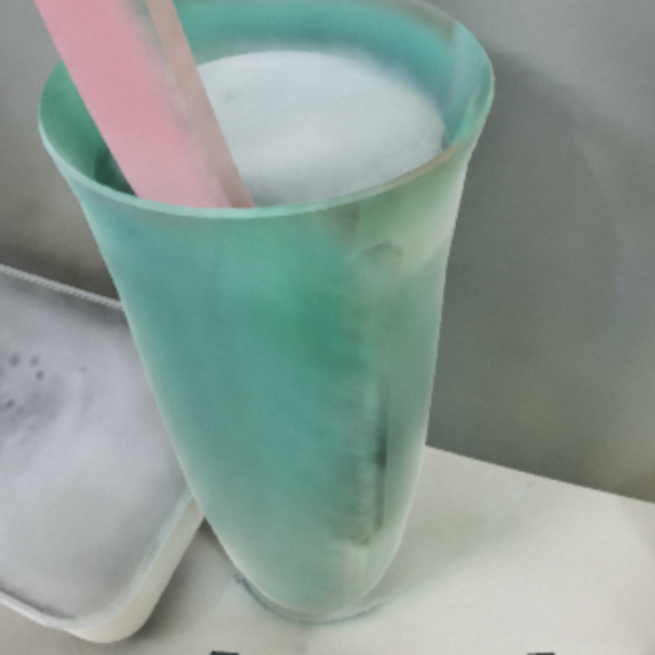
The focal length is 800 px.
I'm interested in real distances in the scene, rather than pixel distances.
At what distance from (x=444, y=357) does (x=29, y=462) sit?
143 millimetres

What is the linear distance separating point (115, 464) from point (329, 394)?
0.129 metres

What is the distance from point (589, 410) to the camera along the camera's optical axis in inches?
9.63

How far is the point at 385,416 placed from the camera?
6.26 inches

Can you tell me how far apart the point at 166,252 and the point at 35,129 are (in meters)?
0.164

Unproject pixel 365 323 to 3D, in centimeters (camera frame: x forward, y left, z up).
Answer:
(13.3, -0.6, 0.1)

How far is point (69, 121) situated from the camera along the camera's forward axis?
0.133m

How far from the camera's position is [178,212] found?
0.344 ft

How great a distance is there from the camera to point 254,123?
0.133 metres

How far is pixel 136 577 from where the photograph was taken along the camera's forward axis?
0.698 feet

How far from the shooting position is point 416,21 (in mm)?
147

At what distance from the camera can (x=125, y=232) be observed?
0.116m

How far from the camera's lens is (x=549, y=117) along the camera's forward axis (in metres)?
0.176

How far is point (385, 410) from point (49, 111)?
84mm

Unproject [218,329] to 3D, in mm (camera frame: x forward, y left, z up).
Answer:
(128, 18, 0)

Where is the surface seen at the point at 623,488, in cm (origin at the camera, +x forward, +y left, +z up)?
(26.8, -10.4, -6.0)
